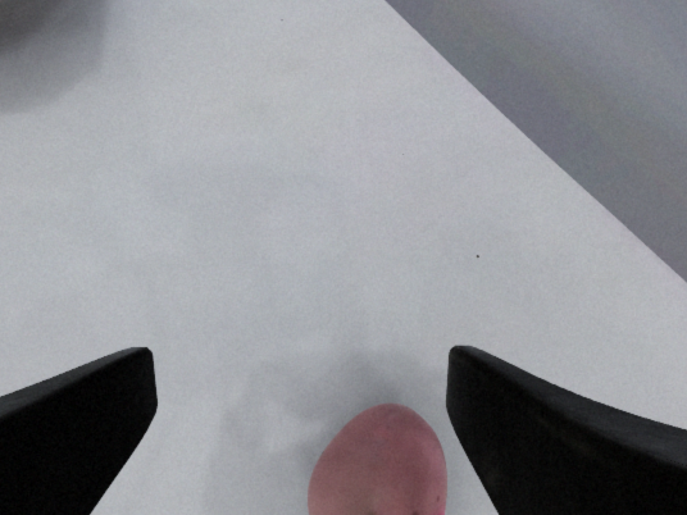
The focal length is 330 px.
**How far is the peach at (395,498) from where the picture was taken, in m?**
0.123 metres

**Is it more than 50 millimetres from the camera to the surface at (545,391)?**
Yes

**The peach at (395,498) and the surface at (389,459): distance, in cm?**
1.2 centimetres

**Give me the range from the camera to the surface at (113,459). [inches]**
3.0 inches

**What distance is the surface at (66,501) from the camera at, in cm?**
6.3 centimetres

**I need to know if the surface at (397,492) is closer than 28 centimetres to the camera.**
Yes

